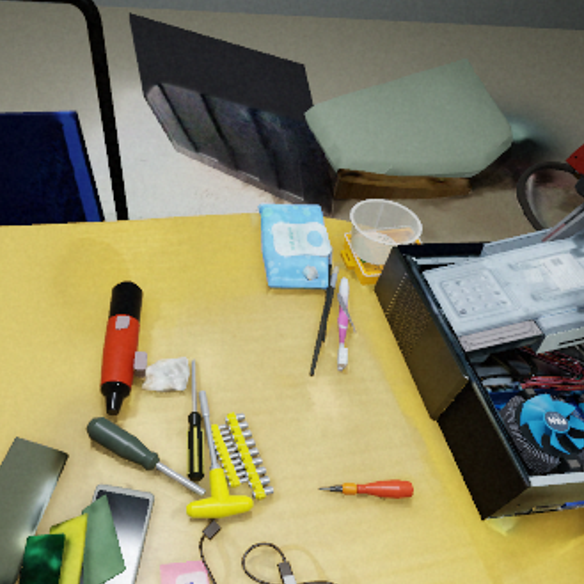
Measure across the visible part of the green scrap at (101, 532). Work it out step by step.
Actual span ≈ 8.5 cm
Edge pixels: (99, 499), (104, 581)
Span in pixels = √((104 − 99)² + (581 − 499)²) = 82 px
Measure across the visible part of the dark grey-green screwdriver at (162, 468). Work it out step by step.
Actual span ≈ 15.6 cm
Edge pixels: (89, 423), (203, 494)
Span in pixels = √((203 − 89)² + (494 − 423)²) = 134 px
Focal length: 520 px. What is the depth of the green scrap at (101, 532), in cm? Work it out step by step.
Distance = focal length × actual span ÷ span in pixels = 520 × 8.5 ÷ 82 = 53.9 cm
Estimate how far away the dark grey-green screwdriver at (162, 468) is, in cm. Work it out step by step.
Distance = focal length × actual span ÷ span in pixels = 520 × 15.6 ÷ 134 = 60.5 cm
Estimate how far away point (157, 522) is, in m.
0.571
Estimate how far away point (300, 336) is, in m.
0.757
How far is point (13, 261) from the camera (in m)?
0.802
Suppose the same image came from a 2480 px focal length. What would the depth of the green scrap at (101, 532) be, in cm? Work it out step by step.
Distance = focal length × actual span ÷ span in pixels = 2480 × 8.5 ÷ 82 = 257.1 cm
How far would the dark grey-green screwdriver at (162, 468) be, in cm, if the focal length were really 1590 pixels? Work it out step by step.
Distance = focal length × actual span ÷ span in pixels = 1590 × 15.6 ÷ 134 = 185.1 cm
